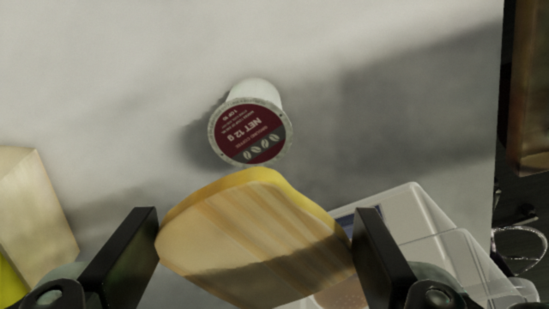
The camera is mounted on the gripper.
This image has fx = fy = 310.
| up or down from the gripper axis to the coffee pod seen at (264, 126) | up |
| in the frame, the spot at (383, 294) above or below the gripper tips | below |
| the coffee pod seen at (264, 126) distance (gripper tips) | 7.1 cm |
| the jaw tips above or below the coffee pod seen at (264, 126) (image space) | below |
